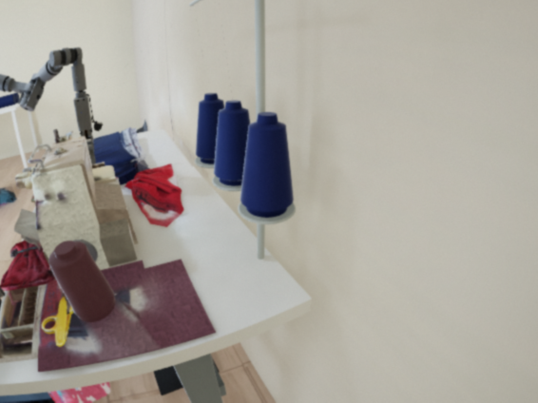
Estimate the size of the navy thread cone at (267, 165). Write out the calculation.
True size ≈ 14.0 cm
Edges: (267, 112), (267, 217)
Apparent size = 217 - 112 = 105 px
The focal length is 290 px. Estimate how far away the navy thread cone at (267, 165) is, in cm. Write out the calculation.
Distance from the camera = focal length * true size / apparent size = 290 * 14.0 / 105 = 38.7 cm
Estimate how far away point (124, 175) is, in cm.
82.0
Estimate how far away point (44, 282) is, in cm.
42.3
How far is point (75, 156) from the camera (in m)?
0.470
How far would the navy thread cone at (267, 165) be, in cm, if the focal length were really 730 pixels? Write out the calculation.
Distance from the camera = focal length * true size / apparent size = 730 * 14.0 / 105 = 97.3 cm
